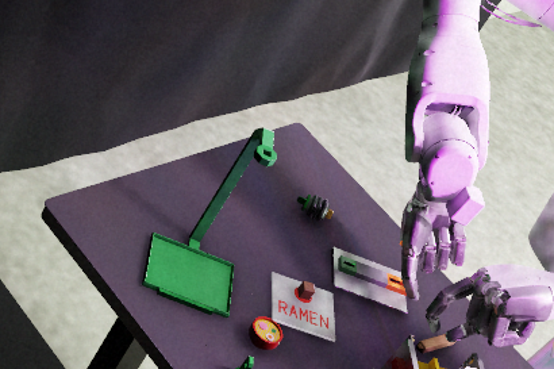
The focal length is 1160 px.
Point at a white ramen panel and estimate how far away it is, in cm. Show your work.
Pixel: (283, 300)
Endpoints: (271, 296), (333, 317)
Size in pixels = sqrt((333 - 271)^2 + (317 - 296)^2) = 65 px
True size ≈ 10.1 cm
Depth = focal length * true size / size in pixels = 1160 * 10.1 / 65 = 180.2 cm
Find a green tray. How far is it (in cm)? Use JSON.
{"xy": [212, 281], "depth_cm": 168.5}
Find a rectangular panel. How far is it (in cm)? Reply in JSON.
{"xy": [379, 285], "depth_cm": 182.0}
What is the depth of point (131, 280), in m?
1.626
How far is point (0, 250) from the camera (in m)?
2.615
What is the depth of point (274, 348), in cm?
164.6
